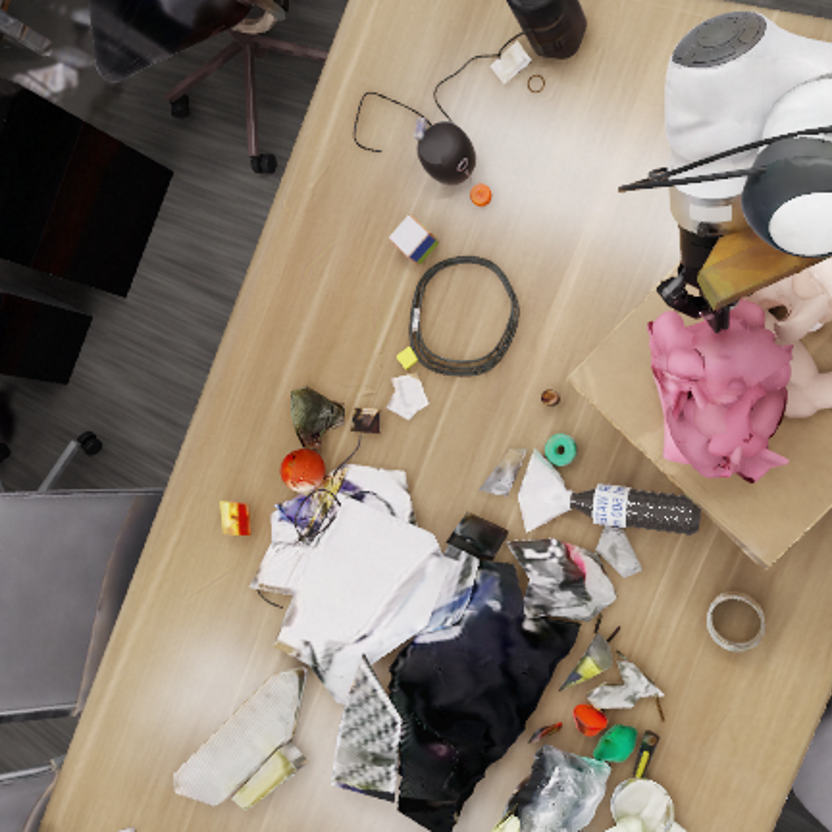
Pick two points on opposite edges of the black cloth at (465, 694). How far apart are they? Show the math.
Physical span ~ 23.0 cm
Endpoints: (402, 650), (519, 733)
Apparent span = sqrt((519 - 402)**2 + (733 - 650)**2) = 143 px
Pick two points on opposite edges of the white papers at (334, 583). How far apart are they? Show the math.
Physical span ~ 36.4 cm
Endpoints: (273, 642), (414, 508)
Apparent span = sqrt((414 - 273)**2 + (642 - 508)**2) = 195 px
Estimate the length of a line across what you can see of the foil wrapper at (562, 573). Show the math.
Physical span ~ 12.3 cm
Endpoints: (562, 541), (562, 618)
Apparent span = 618 - 541 = 77 px
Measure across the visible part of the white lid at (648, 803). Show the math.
Physical span ~ 9.0 cm
Endpoints: (612, 798), (673, 807)
Apparent span = sqrt((673 - 612)**2 + (807 - 798)**2) = 62 px
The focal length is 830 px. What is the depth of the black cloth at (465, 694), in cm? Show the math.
Depth = focal length * physical span / apparent span = 830 * 23.0 / 143 = 133.5 cm
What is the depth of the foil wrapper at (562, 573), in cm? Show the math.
Depth = focal length * physical span / apparent span = 830 * 12.3 / 77 = 132.6 cm
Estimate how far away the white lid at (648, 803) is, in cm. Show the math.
Depth = focal length * physical span / apparent span = 830 * 9.0 / 62 = 120.5 cm
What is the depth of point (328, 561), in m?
1.479
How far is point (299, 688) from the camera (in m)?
1.476
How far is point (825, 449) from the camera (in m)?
0.992
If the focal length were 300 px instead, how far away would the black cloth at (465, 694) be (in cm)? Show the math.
Depth = focal length * physical span / apparent span = 300 * 23.0 / 143 = 48.3 cm
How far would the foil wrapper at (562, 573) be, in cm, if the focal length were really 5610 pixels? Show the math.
Depth = focal length * physical span / apparent span = 5610 * 12.3 / 77 = 896.1 cm
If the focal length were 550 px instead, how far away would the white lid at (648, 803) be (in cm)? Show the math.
Depth = focal length * physical span / apparent span = 550 * 9.0 / 62 = 79.8 cm
